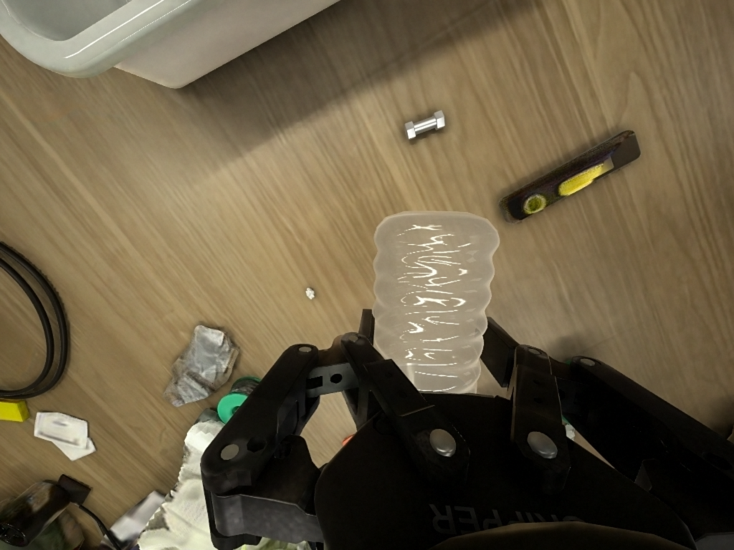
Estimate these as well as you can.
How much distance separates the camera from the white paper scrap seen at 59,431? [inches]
Maybe 13.4 in.
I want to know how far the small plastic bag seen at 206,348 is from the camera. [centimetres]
Around 29.1 cm.
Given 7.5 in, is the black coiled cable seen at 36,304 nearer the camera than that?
no
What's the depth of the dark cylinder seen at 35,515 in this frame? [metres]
It's about 0.340 m away.
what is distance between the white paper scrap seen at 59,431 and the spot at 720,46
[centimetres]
Around 77.0 cm, point to point.
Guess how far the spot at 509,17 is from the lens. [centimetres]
20.4 cm or so.
